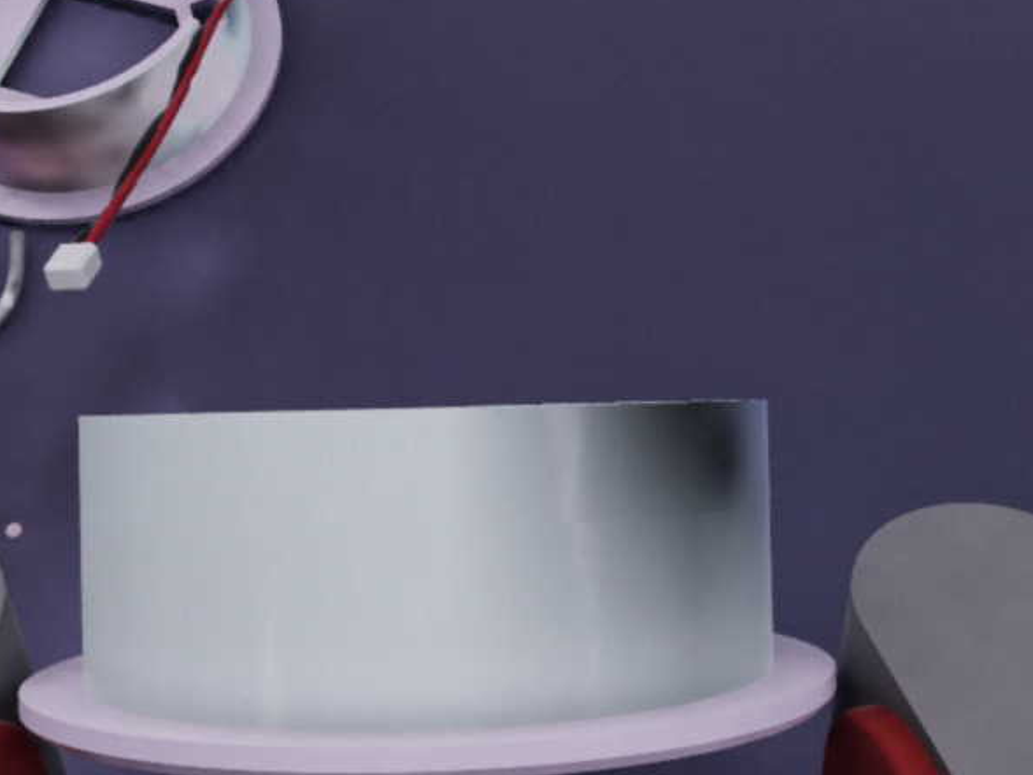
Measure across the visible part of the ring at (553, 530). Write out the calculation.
Physical size ≈ 4.5 cm
Edge pixels: (82, 603), (771, 586)
Size in the image = sqrt((771 - 82)^2 + (603 - 586)^2) = 689 px
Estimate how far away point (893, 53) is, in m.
0.230
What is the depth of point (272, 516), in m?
0.095
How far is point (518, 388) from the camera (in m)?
0.208
